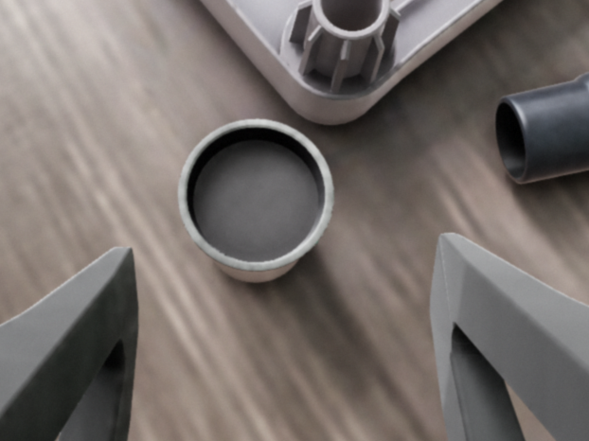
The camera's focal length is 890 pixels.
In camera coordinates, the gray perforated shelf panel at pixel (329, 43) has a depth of 166 mm.
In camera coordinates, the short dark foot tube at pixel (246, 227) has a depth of 162 mm.
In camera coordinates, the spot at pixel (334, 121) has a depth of 197 mm.
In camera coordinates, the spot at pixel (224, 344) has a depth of 191 mm.
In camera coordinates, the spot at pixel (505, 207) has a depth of 199 mm.
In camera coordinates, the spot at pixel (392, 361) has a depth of 192 mm.
